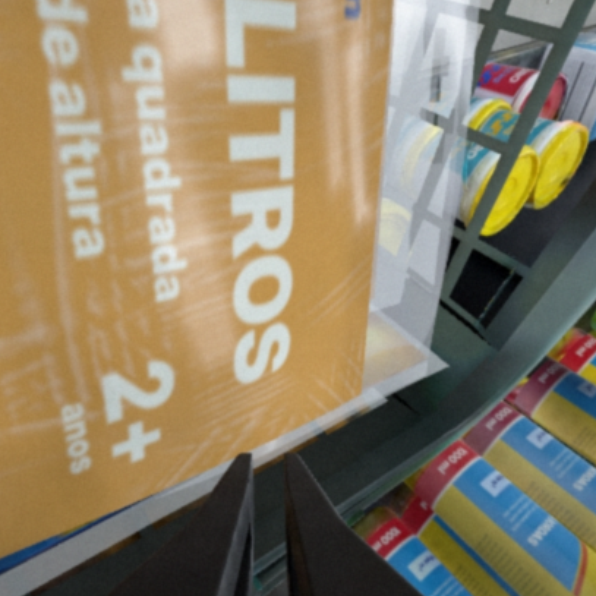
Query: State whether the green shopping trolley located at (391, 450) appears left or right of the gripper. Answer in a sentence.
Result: To bring the tool in line with the green shopping trolley located at (391, 450), nudge it right.
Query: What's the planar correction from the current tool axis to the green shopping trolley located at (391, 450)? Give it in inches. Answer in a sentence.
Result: The in-plane displacement from the gripper axis to the green shopping trolley located at (391, 450) amounts to 2.4 inches to the right and 3.0 inches down.
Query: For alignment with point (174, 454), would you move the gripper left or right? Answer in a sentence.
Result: To line up with point (174, 454), the gripper must shift left.
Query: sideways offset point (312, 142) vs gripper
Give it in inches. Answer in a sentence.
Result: Compared with the fingertips, point (312, 142) sits off to the side by 0.5 inches to the right.
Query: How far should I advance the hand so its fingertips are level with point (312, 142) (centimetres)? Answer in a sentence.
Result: For the fingertips to be even with point (312, 142), the arm must advance 8.0 centimetres.
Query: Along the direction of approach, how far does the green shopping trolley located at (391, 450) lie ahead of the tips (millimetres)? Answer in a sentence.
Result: For the fingertips to be even with the green shopping trolley located at (391, 450), the arm must advance 103 millimetres.
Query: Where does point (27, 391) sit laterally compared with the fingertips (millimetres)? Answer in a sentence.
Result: Compared with the fingertips, point (27, 391) sits off to the side by 64 millimetres to the left.
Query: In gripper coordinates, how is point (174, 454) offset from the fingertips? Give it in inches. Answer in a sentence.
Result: In the gripper frame, the offset from the fingertips to point (174, 454) is 1.3 inches to the left, 1.3 inches down and 1.9 inches forward.
